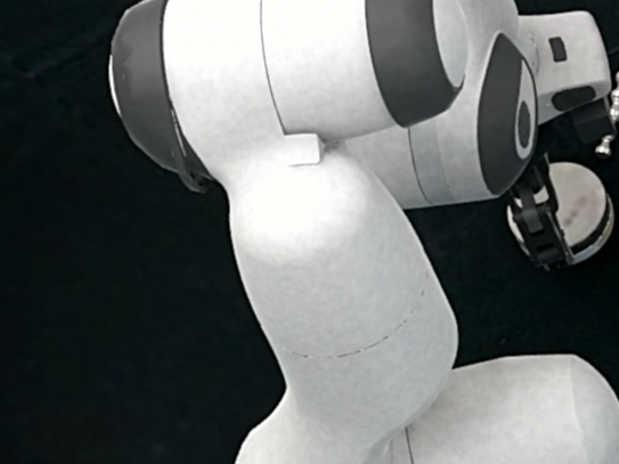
- estimated depth of the spot at [352, 34]: 301 centimeters.
- camera range to the spot at [565, 408]: 320 centimeters.
- measured depth of the spot at [457, 283]: 372 centimeters.
